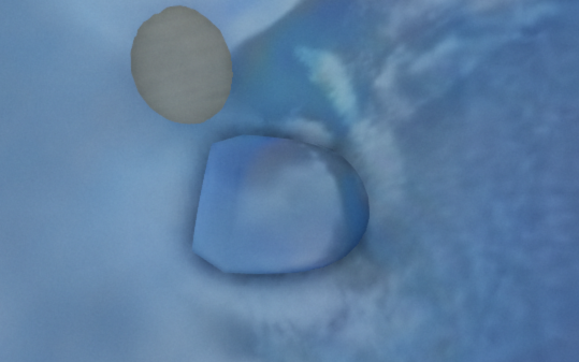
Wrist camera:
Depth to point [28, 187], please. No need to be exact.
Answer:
Roughly 7 centimeters.
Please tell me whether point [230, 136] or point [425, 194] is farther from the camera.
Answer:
Point [230, 136].
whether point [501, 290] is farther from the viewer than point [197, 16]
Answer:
No.
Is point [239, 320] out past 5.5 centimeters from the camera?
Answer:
Yes.
